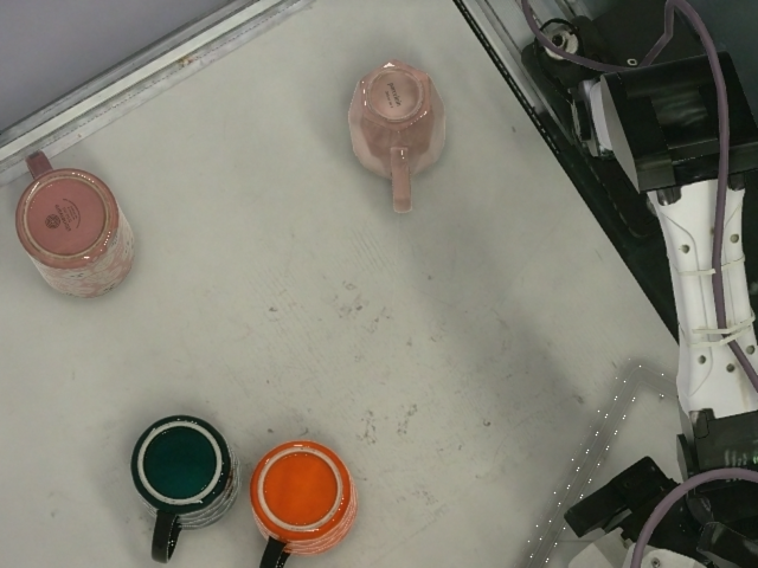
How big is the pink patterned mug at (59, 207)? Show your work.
Real span ≈ 13.6 cm
Endpoints: (26, 157), (113, 288)
Span in the image = √((113 - 26)² + (288 - 157)²) = 157 px
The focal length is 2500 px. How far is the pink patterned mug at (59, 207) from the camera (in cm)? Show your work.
Depth = focal length · real span / span in the image = 2500 · 13.6 / 157 = 216.6 cm
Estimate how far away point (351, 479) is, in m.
2.080
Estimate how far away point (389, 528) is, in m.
2.135
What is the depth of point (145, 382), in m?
2.169
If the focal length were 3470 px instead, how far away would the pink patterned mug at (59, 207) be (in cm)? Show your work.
Depth = focal length · real span / span in the image = 3470 · 13.6 / 157 = 300.6 cm
